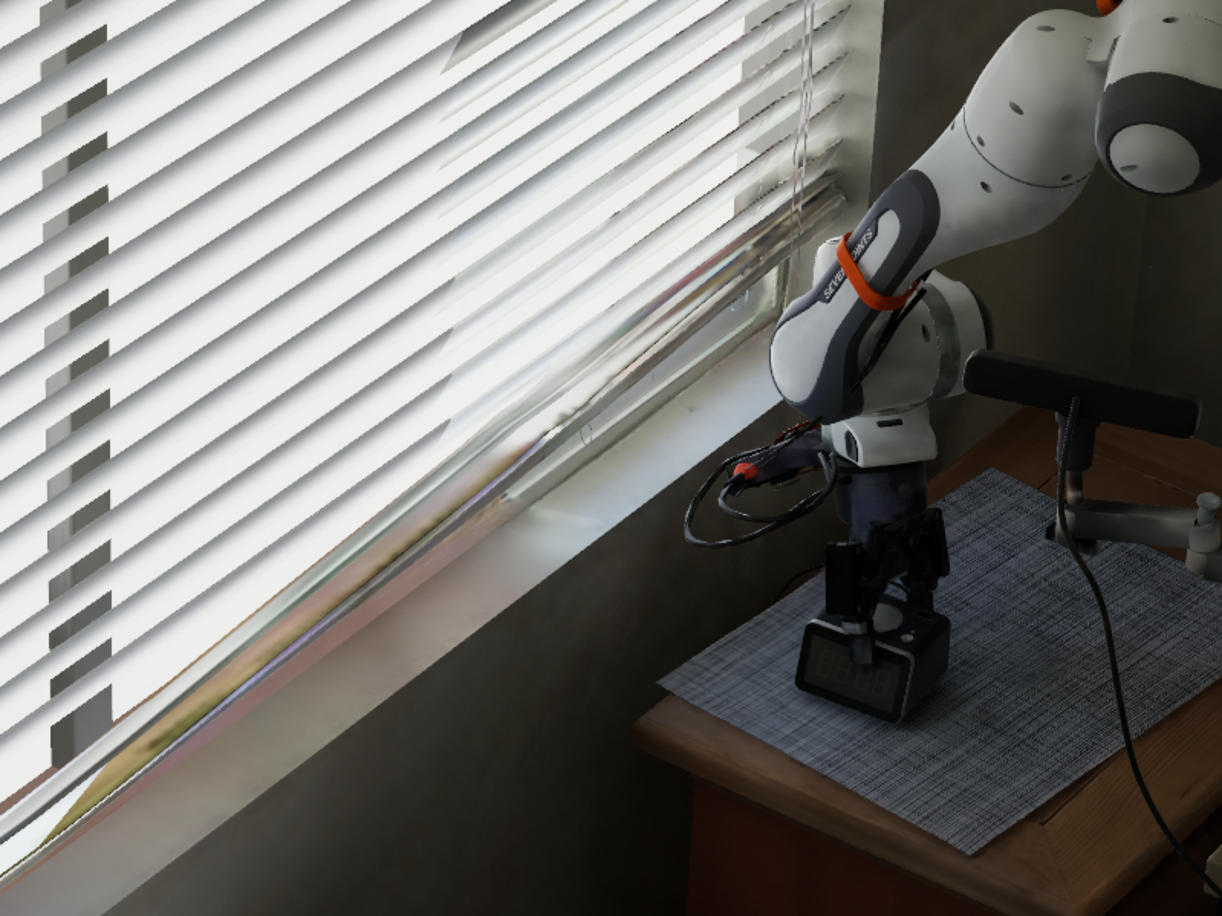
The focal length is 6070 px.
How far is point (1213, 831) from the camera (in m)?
5.006
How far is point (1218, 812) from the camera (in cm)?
501.8
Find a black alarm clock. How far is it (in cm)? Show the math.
Pixel: (886, 685)
Endpoints: (854, 709), (894, 597)
Size in the image = √((894 − 854)² + (709 − 597)²) = 119 px
Physical size ≈ 10.0 cm
Depth = focal length × physical size / size in the image = 6070 × 10.0 / 119 = 510.1 cm
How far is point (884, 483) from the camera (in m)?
4.879
